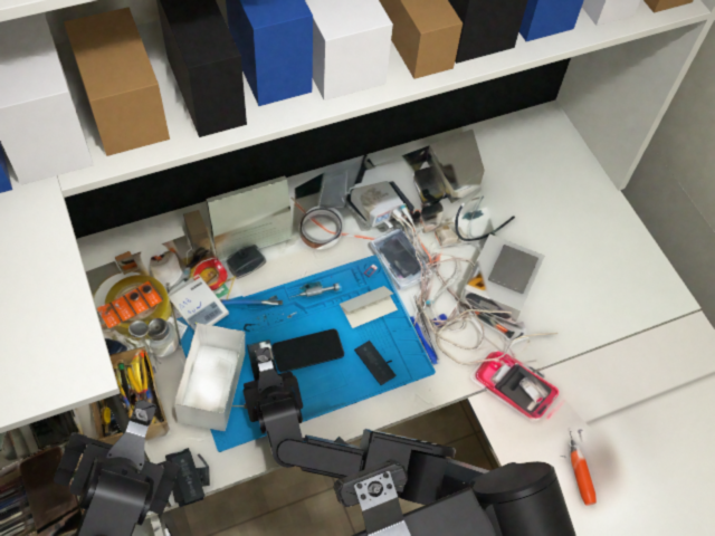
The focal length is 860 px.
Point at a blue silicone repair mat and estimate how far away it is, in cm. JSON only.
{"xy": [329, 391], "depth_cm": 169.9}
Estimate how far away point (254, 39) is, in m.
1.245
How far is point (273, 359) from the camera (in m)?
1.719
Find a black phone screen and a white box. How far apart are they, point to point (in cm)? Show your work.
Black phone screen: at (318, 341), depth ≈ 174.5 cm
White box: at (210, 399), depth ≈ 167.0 cm
Gap in the image plane ≈ 23.3 cm
Depth gap = 174.5 - 167.0 = 7.5 cm
Total distance = √(gap in the image plane² + depth gap²) = √(23.3² + 7.5²) = 24.5 cm
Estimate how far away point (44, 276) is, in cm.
118.9
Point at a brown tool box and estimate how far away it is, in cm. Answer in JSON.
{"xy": [126, 359], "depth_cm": 167.5}
